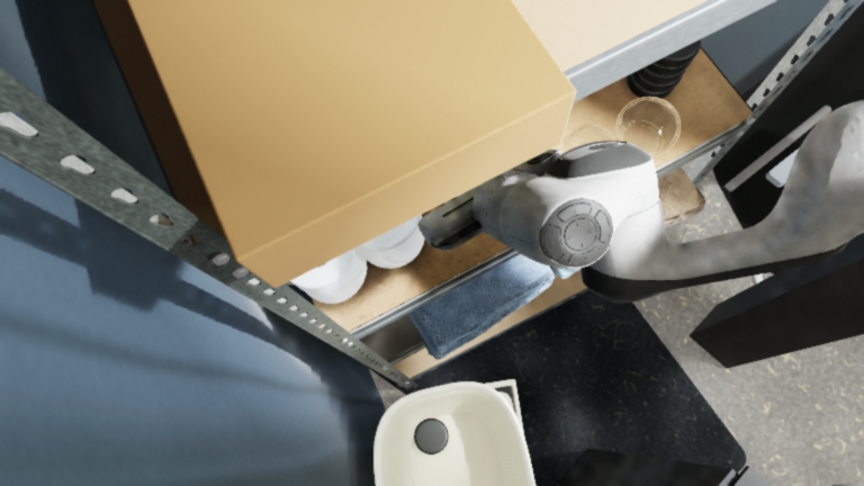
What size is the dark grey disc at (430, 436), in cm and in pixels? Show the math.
Physical size ≈ 7.8 cm
Edge pixels: (419, 448), (443, 424)
Apparent size = √((443 − 419)² + (448 − 424)²) = 34 px
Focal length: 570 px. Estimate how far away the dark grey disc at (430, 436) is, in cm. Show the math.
Depth = focal length × physical size / apparent size = 570 × 7.8 / 34 = 130.8 cm
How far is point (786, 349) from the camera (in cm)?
138.7
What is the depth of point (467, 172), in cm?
39.6
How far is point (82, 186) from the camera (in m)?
0.288
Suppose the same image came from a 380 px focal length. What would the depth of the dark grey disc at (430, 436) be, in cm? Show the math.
Depth = focal length × physical size / apparent size = 380 × 7.8 / 34 = 87.2 cm
